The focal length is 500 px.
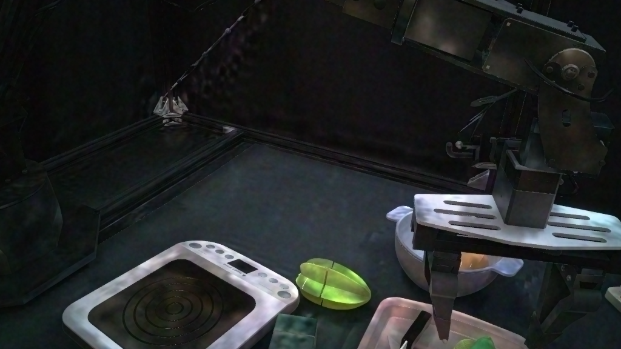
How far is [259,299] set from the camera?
1.549 ft

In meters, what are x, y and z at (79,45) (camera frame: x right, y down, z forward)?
(-0.342, -0.191, 0.736)

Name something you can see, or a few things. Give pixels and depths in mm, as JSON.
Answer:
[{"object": "green ribbed toy", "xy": [310, 289], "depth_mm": 502}, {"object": "black handled utensil", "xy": [409, 341], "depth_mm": 450}]

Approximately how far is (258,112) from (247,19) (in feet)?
0.513

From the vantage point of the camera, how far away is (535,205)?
0.338 meters

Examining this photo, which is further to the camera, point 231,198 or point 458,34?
point 231,198

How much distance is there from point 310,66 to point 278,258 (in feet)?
1.116

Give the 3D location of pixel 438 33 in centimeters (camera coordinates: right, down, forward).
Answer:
(7.9, -8.7, 30.7)

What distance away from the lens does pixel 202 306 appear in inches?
18.07

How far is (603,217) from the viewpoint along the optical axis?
369 millimetres

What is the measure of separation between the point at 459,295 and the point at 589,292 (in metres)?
0.189

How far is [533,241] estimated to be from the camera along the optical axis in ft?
1.092

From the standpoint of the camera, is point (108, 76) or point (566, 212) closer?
point (566, 212)

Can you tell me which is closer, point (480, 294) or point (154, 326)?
point (154, 326)

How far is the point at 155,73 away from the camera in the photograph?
0.911 m

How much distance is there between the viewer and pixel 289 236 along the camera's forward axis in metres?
0.626

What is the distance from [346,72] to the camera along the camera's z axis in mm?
765

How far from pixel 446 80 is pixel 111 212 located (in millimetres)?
483
